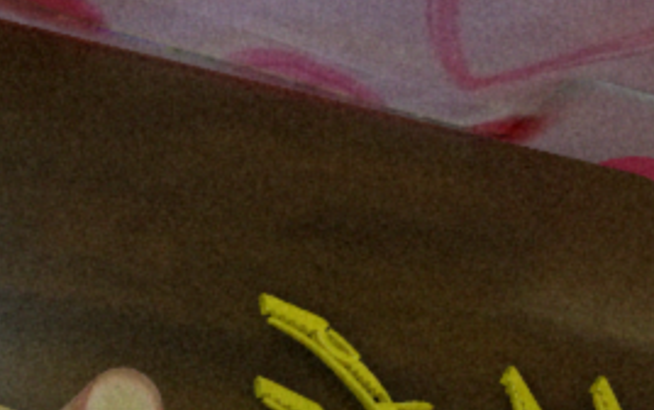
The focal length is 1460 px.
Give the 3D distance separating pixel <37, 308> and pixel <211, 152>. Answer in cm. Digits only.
13.3

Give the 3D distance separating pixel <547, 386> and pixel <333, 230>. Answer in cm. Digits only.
15.3

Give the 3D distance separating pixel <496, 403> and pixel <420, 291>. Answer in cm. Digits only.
7.6

